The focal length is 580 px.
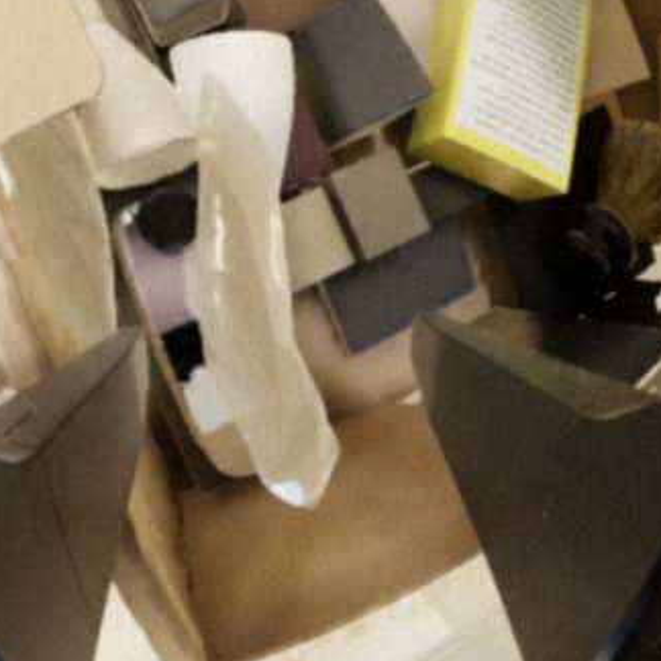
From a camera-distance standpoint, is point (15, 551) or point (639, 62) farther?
point (639, 62)

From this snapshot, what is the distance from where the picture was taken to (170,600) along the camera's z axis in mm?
106

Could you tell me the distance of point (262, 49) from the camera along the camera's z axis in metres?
0.128

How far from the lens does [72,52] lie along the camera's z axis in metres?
0.077

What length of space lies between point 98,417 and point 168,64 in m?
0.115

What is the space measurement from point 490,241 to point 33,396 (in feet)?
0.631

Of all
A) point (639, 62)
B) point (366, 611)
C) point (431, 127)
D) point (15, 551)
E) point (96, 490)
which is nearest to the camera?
point (15, 551)

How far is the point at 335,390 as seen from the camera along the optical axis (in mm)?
215

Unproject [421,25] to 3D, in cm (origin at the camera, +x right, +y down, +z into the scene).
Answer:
(3.2, -9.5, 16.6)

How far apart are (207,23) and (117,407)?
105 mm

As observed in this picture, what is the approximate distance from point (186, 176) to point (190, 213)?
0.059 ft

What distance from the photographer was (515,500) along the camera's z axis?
0.263ft

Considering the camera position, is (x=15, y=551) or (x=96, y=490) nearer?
(x=15, y=551)

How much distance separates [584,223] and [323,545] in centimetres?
13.4

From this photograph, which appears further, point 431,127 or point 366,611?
point 431,127

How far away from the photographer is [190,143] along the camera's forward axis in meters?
0.158

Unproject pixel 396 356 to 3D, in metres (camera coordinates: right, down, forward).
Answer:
(0.025, 0.010, 0.221)

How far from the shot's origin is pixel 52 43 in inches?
3.02

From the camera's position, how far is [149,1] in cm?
11.7

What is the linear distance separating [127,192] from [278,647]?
135 mm

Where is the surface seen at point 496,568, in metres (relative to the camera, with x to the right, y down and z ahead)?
(0.028, 0.038, 0.085)

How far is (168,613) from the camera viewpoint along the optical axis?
4.10 inches

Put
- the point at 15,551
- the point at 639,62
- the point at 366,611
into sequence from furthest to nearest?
the point at 639,62 > the point at 366,611 > the point at 15,551
